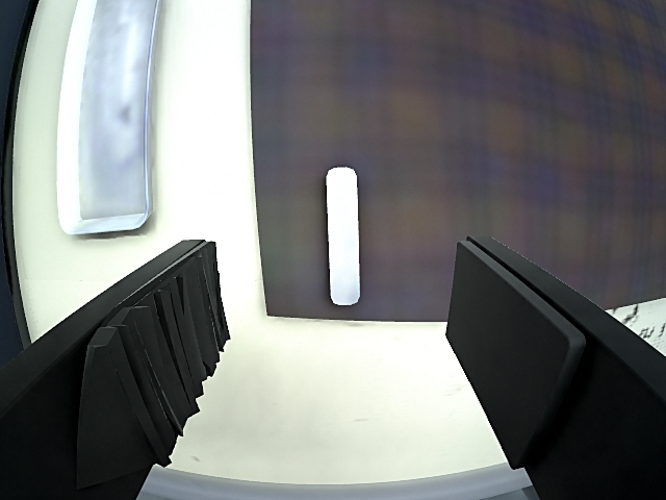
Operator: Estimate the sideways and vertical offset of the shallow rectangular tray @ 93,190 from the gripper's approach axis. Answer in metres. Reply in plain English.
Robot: In gripper coordinates, pointing the fingers straight at the shallow rectangular tray @ 93,190 calls for a shift of 0.168 m to the left and 0.019 m up.
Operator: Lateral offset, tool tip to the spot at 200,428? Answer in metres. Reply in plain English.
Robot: Centering the tool tip on the spot at 200,428 calls for a sideways translation of 0.104 m to the left.
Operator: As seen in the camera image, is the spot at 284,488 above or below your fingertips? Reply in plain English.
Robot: In the camera image, the spot at 284,488 is below the fingertips.
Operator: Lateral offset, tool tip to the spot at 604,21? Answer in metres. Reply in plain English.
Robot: Centering the tool tip on the spot at 604,21 calls for a sideways translation of 0.217 m to the right.
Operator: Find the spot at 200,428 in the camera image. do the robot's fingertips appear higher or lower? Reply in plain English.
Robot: In the camera image, the robot's fingertips appear higher than the spot at 200,428.
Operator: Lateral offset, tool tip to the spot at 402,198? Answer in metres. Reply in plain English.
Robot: Centering the tool tip on the spot at 402,198 calls for a sideways translation of 0.036 m to the right.
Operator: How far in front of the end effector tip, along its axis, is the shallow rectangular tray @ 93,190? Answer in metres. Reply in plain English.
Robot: Along the gripper's pointing direction, the shallow rectangular tray @ 93,190 lies ahead of the fingertips by 0.111 m.
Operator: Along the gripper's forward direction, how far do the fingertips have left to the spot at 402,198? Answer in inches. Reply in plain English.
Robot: The approach depth from the fingertips to the spot at 402,198 is about 4.2 in.
